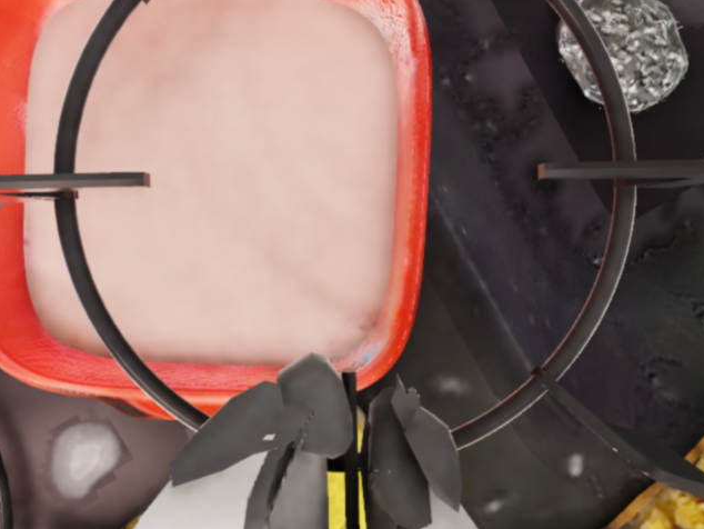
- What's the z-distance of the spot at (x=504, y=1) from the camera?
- 303 mm
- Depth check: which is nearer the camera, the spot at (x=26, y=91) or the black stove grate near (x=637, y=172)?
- the black stove grate near (x=637, y=172)
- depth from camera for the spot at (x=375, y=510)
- 102 mm
